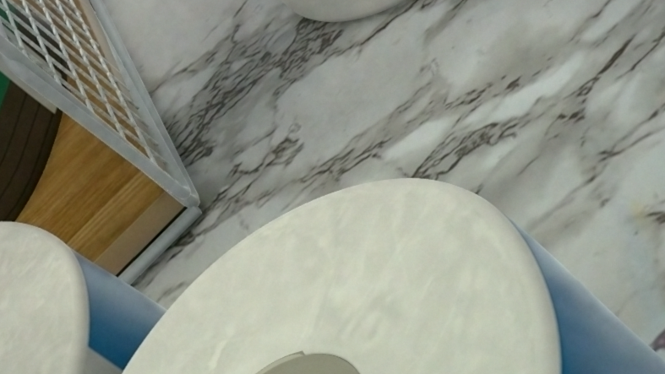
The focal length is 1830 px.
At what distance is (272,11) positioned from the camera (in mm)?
597

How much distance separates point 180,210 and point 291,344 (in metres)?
0.243

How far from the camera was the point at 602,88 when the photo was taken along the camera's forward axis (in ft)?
1.549

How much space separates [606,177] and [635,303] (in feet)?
0.136

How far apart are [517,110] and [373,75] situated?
65 millimetres

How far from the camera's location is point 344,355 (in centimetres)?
31.9

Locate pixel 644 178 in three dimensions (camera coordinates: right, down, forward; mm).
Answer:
(76, -2, 444)

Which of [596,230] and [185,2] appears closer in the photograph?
[596,230]

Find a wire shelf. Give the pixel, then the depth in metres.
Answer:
(106, 169), 0.582 metres

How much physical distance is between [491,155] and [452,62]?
0.044 metres

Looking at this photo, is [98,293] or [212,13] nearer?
[98,293]

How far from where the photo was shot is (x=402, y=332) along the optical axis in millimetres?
312

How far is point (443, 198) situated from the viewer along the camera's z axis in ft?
1.055

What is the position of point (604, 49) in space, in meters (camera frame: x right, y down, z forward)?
(0.072, -0.036, 0.480)

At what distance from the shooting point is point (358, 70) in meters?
0.547

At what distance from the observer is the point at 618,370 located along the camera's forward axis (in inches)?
11.97

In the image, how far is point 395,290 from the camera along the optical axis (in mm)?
319

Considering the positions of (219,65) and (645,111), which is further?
(219,65)
